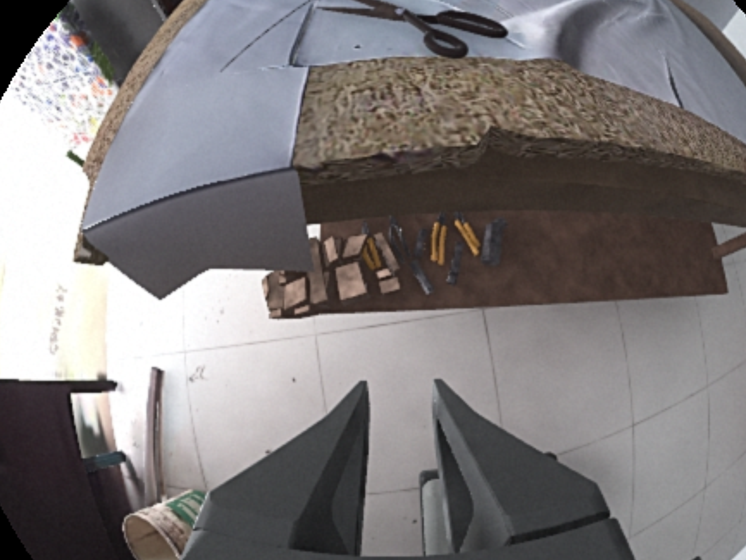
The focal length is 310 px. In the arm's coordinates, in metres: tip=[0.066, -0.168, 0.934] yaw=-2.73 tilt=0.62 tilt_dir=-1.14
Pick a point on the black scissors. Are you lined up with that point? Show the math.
Black scissors: pixel (419, 21)
Spot straight below the gripper: (404, 364)
Gap right in the picture ≈ 0.029 m
Gap up in the picture ≈ 0.370 m
Picture right, in the arm's axes = (cos(yaw), sin(yaw)) = (cos(-2.73), sin(-2.73)) = (-0.916, -0.400)
Picture up, in the arm's axes = (-sin(yaw), cos(yaw)) = (0.400, -0.916)
Move = gap right × picture right + gap up × picture up = 0.029 × (-0.916, -0.400) + 0.370 × (0.400, -0.916) = (0.121, -0.351) m
Goal = tip + move = (0.066, -0.168) + (0.121, -0.351) = (0.187, -0.519) m
Distance to move = √(0.121² + (-0.351)²) = 0.371 m
Lined up (within 0.02 m)? 0.371 ≥ 0.02, so no
